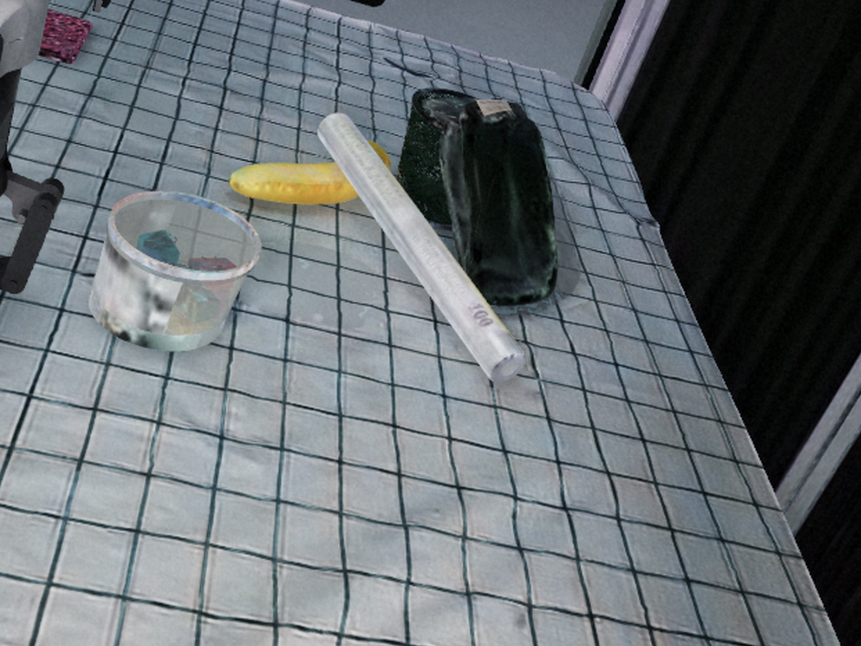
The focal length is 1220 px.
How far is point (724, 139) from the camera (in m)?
1.594
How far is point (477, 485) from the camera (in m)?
0.796
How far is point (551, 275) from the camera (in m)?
1.024
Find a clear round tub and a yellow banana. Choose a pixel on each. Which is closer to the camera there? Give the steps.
Clear round tub: at (178, 323), depth: about 80.0 cm
Yellow banana: at (309, 189), depth: about 103.2 cm
Comparison: 80.0 < 103.2
Closer to the camera: clear round tub
